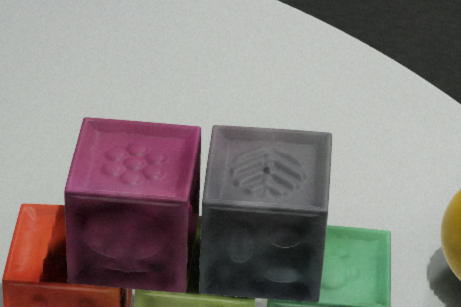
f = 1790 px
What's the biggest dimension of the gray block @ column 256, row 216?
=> Tip to tip, the gray block @ column 256, row 216 measures about 7.5 cm.
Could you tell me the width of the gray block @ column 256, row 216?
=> Width-wise, the gray block @ column 256, row 216 comes in at 5.4 cm.
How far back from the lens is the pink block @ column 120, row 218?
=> The pink block @ column 120, row 218 sits 76.9 cm from the camera.
